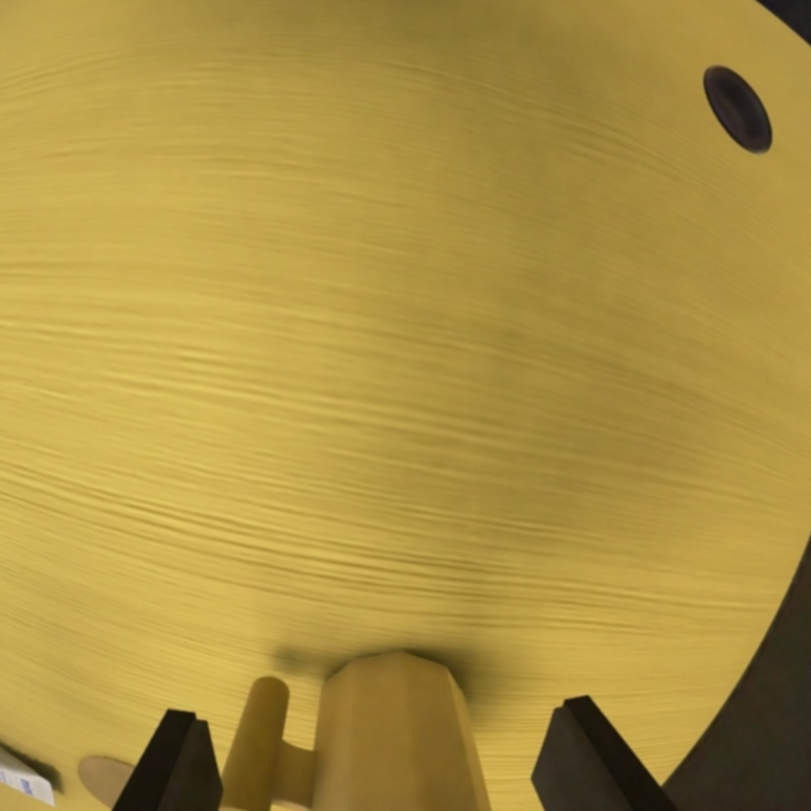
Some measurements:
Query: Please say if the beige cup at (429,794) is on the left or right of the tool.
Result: Right
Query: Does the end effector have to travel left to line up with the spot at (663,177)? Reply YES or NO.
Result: NO
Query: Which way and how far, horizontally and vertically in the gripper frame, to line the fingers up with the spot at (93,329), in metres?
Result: 0.124 m to the left, 0.110 m up
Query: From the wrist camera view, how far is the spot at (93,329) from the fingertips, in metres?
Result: 0.202 m
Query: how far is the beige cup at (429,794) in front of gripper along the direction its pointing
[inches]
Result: 1.3 in
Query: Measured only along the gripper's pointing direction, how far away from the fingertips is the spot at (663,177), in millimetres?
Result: 98 mm
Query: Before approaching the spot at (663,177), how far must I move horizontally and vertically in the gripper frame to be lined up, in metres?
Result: 0.148 m to the right, 0.191 m up
